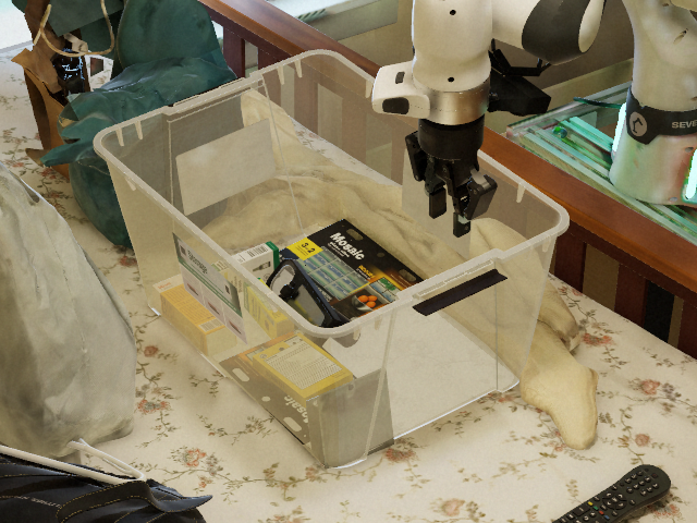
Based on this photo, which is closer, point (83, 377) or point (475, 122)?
point (475, 122)

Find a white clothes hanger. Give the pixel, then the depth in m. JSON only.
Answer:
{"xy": [92, 474], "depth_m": 2.376}

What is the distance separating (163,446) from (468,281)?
1.441 feet

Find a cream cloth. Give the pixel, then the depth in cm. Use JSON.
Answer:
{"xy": [569, 384], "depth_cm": 256.9}

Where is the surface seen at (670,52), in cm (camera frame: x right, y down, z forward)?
(43.5, -28.2, 274.2)

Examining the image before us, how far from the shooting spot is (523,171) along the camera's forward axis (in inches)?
111.51

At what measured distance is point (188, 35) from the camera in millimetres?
2819

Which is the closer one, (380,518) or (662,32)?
(380,518)

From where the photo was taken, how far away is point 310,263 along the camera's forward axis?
111.06 inches

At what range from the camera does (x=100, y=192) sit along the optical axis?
2.826 meters

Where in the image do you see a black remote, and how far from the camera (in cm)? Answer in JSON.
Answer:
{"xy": [616, 505], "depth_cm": 239.8}

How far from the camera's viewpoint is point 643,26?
2.741 meters

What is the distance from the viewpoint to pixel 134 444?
2522mm

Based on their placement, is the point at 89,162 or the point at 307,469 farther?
the point at 89,162

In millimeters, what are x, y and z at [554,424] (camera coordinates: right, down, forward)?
(260, 205, 2558)

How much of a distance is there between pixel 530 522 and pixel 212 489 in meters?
0.385

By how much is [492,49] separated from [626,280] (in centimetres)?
54.3

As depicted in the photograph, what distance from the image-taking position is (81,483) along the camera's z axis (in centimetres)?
233.9

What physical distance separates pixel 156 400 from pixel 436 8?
703 mm

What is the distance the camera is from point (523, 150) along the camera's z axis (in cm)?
287.7

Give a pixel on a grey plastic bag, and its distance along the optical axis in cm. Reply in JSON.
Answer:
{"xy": [29, 363], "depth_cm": 240.2}
